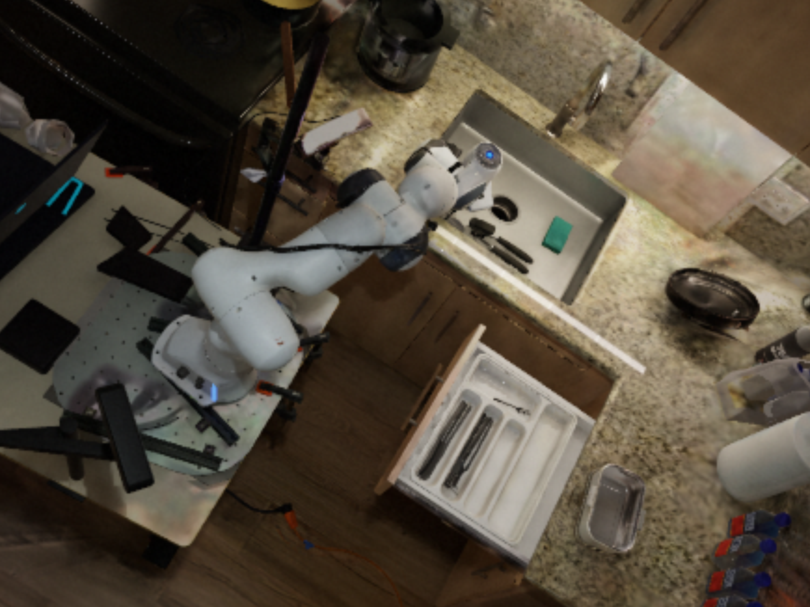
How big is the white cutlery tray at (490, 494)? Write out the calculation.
Physical size ≈ 30.2 cm
Edge pixels: (441, 416), (549, 479)
Size in the image = √((549 - 441)² + (479 - 416)²) = 125 px
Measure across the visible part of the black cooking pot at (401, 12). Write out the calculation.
Physical size ≈ 24.0 cm
Edge pixels: (361, 32), (455, 39)
Size in the image = √((455 - 361)² + (39 - 32)²) = 94 px
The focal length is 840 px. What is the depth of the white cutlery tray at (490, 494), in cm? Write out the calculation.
Depth = focal length · physical size / size in the image = 840 · 30.2 / 125 = 202.9 cm
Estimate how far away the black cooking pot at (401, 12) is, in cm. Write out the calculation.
Depth = focal length · physical size / size in the image = 840 · 24.0 / 94 = 214.5 cm
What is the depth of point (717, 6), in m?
1.575
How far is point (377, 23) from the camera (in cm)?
206.4
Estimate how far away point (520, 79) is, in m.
2.336
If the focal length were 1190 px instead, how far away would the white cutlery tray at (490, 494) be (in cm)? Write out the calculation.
Depth = focal length · physical size / size in the image = 1190 · 30.2 / 125 = 287.5 cm
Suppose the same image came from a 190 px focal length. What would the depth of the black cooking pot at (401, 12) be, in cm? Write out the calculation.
Depth = focal length · physical size / size in the image = 190 · 24.0 / 94 = 48.5 cm
